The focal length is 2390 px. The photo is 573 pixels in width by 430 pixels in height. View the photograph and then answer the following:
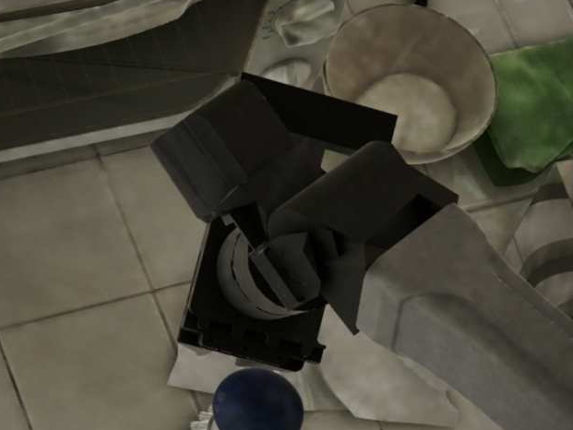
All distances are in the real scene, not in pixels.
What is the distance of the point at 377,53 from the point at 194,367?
11.29 inches

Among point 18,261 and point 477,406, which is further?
point 18,261

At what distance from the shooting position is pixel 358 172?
1.174 m

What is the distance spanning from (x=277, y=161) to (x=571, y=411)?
21.4 centimetres

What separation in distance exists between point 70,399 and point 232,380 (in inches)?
4.72

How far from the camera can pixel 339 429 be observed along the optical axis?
5.189ft

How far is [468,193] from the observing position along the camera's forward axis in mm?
1699

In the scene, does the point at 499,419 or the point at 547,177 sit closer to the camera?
the point at 499,419

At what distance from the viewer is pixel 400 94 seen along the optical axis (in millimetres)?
1710

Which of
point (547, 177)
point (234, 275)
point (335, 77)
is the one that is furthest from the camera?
point (335, 77)

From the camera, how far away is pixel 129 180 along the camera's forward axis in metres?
1.647

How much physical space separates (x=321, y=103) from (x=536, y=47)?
48.5 centimetres

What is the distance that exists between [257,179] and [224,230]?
12.7 centimetres

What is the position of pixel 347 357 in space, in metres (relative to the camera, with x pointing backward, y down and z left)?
(-1.599, 0.095, -0.041)

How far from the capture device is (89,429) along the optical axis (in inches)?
60.83

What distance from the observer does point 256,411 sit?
1485mm

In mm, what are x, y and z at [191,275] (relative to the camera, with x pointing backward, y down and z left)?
(-1619, 41, 64)

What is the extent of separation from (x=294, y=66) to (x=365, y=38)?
0.098 meters

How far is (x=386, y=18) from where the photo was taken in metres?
1.702

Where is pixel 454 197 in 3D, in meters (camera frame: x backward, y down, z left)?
(-1.167, -0.009, -0.082)

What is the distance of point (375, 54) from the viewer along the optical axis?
1714 millimetres

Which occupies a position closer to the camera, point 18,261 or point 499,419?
point 499,419

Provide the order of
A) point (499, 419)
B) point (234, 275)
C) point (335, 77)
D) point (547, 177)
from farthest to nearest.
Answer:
point (335, 77) → point (547, 177) → point (234, 275) → point (499, 419)
